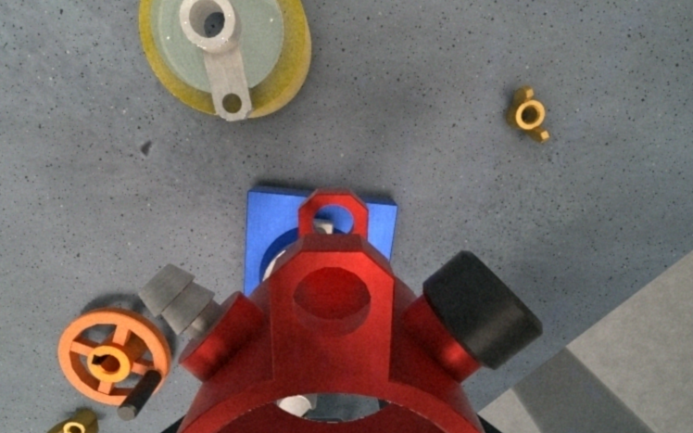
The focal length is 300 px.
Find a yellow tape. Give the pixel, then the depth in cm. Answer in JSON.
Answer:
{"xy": [287, 69], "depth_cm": 18.5}

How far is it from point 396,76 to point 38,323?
0.41 meters

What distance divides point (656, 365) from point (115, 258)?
70.59 inches

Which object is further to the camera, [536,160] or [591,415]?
[591,415]

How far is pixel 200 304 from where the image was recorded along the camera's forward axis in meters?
0.07

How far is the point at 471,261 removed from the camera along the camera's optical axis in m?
0.07

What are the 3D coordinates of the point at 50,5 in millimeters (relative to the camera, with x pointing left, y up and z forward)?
(231, 165, 206)

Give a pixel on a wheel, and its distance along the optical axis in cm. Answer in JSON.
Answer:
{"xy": [134, 327], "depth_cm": 26.1}

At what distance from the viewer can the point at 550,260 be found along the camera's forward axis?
0.28m

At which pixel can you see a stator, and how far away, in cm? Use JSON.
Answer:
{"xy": [343, 296], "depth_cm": 7.9}

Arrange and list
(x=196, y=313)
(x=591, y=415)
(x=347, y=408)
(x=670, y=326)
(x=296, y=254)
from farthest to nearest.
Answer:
1. (x=670, y=326)
2. (x=591, y=415)
3. (x=347, y=408)
4. (x=196, y=313)
5. (x=296, y=254)

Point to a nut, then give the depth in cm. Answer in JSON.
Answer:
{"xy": [512, 118], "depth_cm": 23.3}

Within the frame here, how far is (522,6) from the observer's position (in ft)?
0.72

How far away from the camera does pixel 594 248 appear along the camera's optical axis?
282 mm

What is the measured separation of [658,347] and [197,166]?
172.0 centimetres

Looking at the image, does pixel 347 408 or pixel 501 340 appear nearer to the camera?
pixel 501 340

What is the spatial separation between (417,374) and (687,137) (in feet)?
1.13

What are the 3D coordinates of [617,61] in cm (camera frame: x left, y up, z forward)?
(-21.3, 12.5, 23.4)

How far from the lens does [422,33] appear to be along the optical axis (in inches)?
8.75

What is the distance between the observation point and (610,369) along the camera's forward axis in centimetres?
126.4

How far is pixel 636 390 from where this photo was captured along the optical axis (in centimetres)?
129.7
